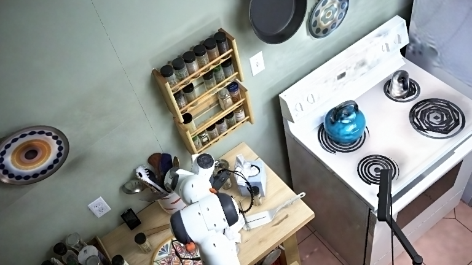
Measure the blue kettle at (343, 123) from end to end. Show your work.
Actual span ≈ 19.6 cm
Edges: (326, 132), (363, 114)
Span in the image = √((363 − 326)² + (132 − 114)²) = 41 px
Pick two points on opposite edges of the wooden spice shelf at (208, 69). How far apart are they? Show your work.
Actual span ≈ 33.9 cm
Edges: (163, 98), (237, 52)
Span in the image = √((237 − 163)² + (98 − 52)²) = 87 px
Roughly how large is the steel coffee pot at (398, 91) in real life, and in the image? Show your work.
Actual span ≈ 14.7 cm
Edges: (398, 98), (400, 69)
Span in the image = √((400 − 398)² + (98 − 69)²) = 29 px
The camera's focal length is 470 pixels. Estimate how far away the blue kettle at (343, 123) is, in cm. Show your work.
Distance = focal length × actual span / span in the image = 470 × 19.6 / 41 = 224.7 cm
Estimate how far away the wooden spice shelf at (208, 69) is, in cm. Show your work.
Distance = focal length × actual span / span in the image = 470 × 33.9 / 87 = 183.1 cm
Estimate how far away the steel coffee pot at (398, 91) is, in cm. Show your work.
Distance = focal length × actual span / span in the image = 470 × 14.7 / 29 = 238.2 cm
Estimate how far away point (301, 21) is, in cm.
187.3
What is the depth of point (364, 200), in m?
2.090
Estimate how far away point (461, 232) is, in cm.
285.6
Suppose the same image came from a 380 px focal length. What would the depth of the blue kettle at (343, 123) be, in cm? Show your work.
Distance = focal length × actual span / span in the image = 380 × 19.6 / 41 = 181.7 cm
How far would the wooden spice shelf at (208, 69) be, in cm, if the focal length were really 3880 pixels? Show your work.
Distance = focal length × actual span / span in the image = 3880 × 33.9 / 87 = 1511.9 cm
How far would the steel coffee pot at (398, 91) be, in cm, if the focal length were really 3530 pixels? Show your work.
Distance = focal length × actual span / span in the image = 3530 × 14.7 / 29 = 1789.3 cm
